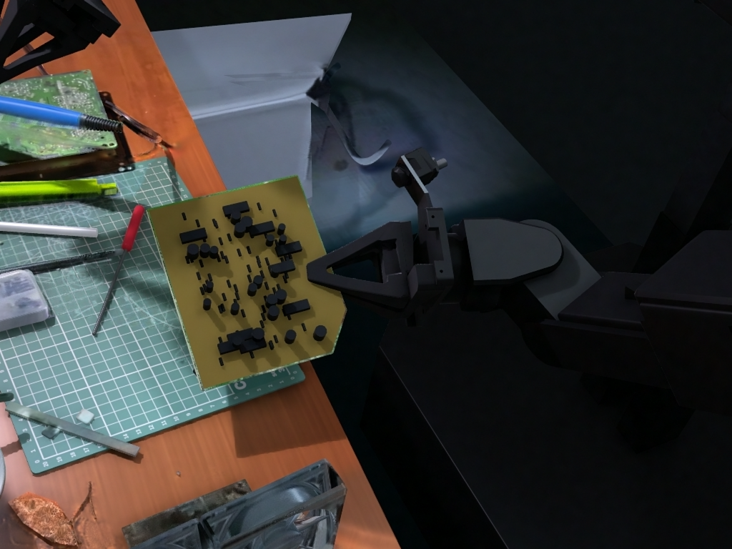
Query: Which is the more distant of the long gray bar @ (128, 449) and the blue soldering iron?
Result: the blue soldering iron
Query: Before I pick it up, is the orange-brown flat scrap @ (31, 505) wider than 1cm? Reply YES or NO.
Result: YES
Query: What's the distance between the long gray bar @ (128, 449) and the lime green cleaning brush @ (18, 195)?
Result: approximately 28.3cm
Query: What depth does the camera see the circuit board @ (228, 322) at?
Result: approximately 73.9cm
